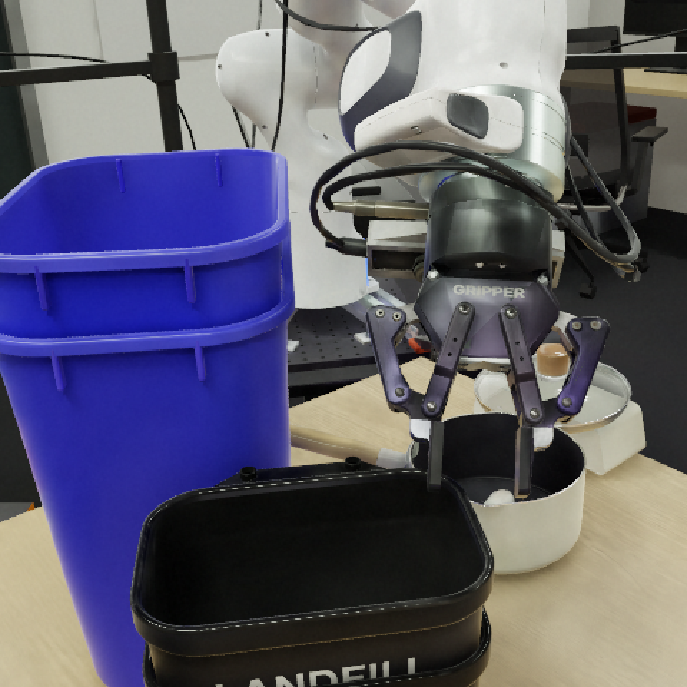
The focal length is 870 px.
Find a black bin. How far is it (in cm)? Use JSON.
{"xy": [377, 564], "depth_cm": 56.6}
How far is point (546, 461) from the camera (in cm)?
87.5
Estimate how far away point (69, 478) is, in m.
0.560
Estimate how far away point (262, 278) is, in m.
0.532
